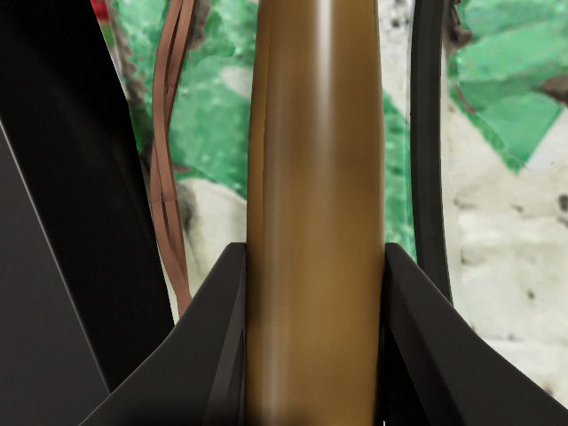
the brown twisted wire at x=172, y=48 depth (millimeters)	212
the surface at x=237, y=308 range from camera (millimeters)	98
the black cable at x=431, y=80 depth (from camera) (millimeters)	209
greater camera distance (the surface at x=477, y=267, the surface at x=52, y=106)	surface at x=52, y=106
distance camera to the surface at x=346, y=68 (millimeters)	102
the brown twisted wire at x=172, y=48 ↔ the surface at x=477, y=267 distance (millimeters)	123
